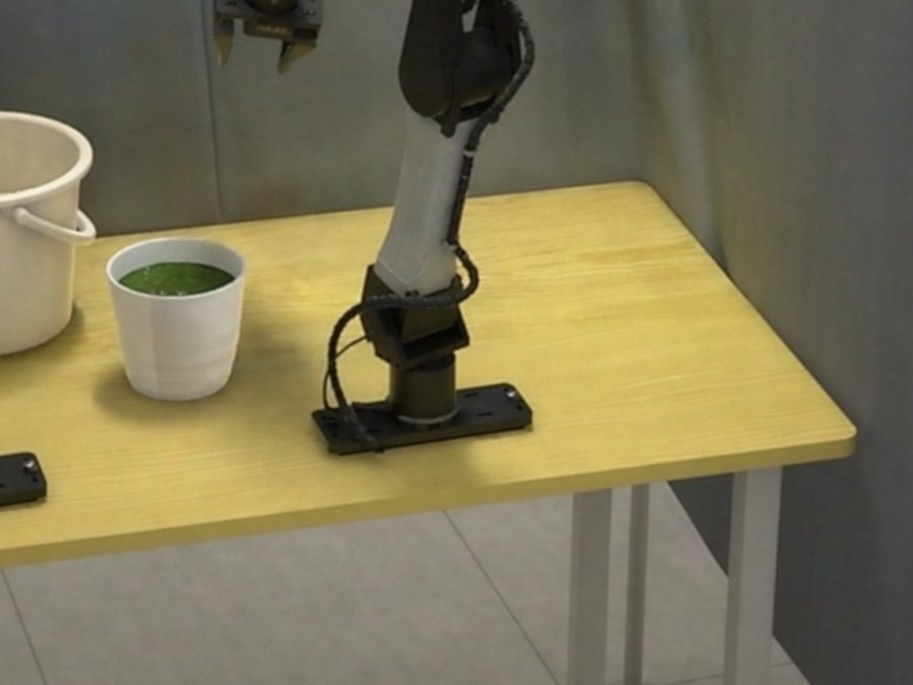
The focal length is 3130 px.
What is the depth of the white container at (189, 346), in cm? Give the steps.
Real size ~ 16.3 cm
Opposite edges: (176, 236), (176, 401)
Apparent size = 401 - 236 = 165 px
Distance = focal length * real size / apparent size = 3130 * 16.3 / 165 = 309.2 cm
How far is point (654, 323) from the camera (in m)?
3.116
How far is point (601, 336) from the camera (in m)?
3.089
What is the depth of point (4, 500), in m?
2.767
